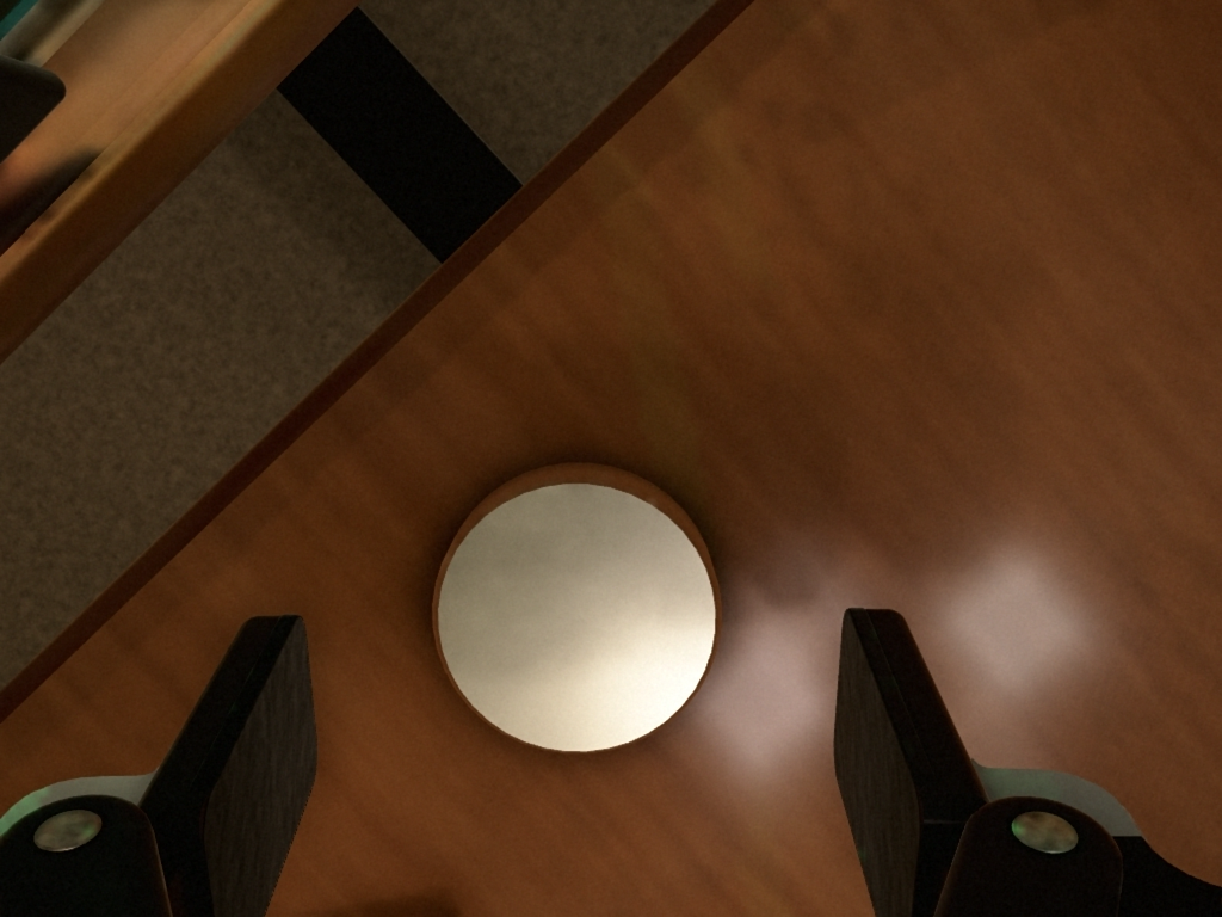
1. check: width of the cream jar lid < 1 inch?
nope
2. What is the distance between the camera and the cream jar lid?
6.3 inches
